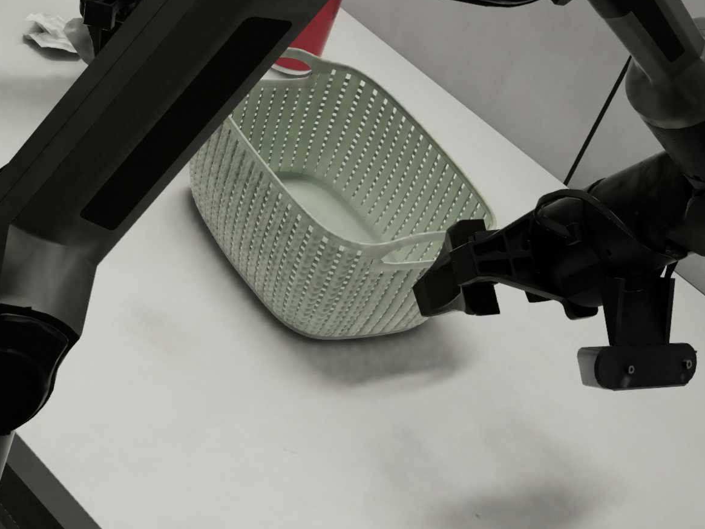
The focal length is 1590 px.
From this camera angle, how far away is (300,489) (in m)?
0.923

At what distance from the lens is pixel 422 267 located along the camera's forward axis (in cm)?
101.7

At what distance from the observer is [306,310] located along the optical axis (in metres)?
1.016

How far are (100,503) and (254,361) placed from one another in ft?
0.576

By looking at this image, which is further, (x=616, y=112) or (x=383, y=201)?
(x=616, y=112)

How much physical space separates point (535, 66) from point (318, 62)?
0.252m

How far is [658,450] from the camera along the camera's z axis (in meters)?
1.072

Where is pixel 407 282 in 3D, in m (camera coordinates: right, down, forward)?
(0.036, 0.012, 1.022)

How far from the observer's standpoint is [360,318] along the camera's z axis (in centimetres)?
103.0

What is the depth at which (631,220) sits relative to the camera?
829 mm

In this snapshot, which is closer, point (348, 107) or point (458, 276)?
point (458, 276)

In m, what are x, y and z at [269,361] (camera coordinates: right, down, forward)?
(-0.053, 0.061, 1.009)

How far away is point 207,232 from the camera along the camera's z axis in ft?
3.611

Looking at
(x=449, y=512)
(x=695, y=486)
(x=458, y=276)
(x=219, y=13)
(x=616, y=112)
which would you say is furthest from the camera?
(x=616, y=112)

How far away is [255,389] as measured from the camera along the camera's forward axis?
38.65 inches

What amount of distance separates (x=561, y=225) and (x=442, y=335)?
0.248 meters

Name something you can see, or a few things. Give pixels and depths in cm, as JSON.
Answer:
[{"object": "green basket", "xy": [275, 213], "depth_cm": 100.8}]

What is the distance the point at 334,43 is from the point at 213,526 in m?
0.626
